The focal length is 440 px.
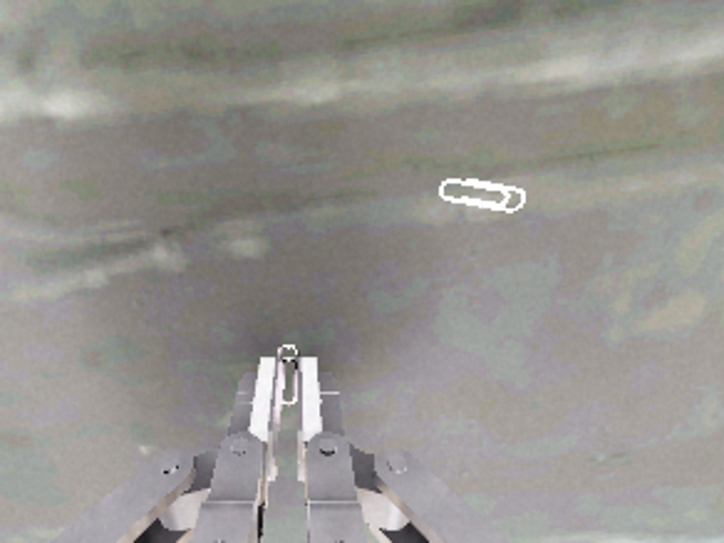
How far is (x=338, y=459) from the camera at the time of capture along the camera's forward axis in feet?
0.368

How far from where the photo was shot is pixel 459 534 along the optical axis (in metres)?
0.097

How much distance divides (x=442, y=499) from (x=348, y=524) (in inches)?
1.04

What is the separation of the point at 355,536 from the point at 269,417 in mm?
46

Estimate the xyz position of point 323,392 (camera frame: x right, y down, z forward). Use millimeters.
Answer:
(-14, 44, 143)

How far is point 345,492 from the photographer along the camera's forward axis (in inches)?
4.08

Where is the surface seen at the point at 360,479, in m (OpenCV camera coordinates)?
(-0.001, 0.058, 0.113)

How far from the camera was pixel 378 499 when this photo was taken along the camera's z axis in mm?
111

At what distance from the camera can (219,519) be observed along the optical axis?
88mm

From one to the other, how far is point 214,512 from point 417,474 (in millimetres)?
51

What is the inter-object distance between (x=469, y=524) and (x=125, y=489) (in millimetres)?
83

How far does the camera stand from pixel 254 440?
115mm

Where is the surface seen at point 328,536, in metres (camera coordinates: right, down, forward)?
(-0.007, 0.058, 0.088)

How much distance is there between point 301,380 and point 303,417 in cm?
1.7

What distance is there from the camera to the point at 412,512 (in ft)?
0.334

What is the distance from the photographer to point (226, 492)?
0.099 m

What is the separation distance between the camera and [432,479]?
11.0 cm
